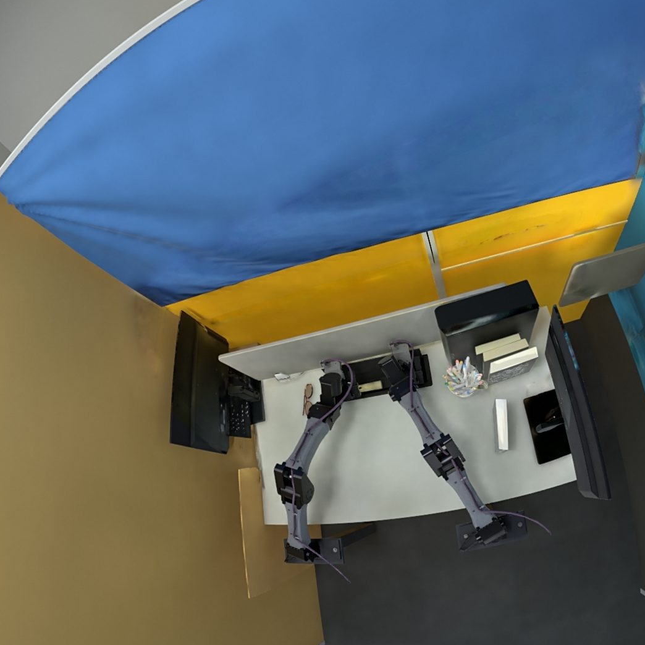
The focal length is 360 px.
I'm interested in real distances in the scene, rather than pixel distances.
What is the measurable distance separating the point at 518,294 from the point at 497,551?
140.2 cm

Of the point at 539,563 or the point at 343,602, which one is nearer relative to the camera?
the point at 539,563

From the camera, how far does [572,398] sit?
0.733 m

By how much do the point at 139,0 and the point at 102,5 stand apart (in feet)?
0.623

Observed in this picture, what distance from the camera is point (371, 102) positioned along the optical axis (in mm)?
613

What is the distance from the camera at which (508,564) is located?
1.365 metres

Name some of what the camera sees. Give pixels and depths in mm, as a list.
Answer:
- black computer tower (482, 318): 894 mm
- black monitor (194, 379): 1233 mm

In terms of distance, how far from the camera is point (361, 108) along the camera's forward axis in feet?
2.049

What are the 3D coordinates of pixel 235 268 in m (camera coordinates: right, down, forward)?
(-0.269, -0.164, 1.083)

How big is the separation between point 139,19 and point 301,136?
4.277ft

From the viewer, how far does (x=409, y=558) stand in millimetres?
1585

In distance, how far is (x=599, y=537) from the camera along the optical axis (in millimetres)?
1208

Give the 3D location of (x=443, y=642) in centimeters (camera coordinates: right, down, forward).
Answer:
(58.2, 170.3, 129.6)

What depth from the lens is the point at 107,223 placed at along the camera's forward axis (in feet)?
2.721

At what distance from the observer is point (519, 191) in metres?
0.819

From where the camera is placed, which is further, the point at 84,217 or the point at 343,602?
the point at 343,602

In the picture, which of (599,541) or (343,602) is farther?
(343,602)

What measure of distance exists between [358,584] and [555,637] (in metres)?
1.133
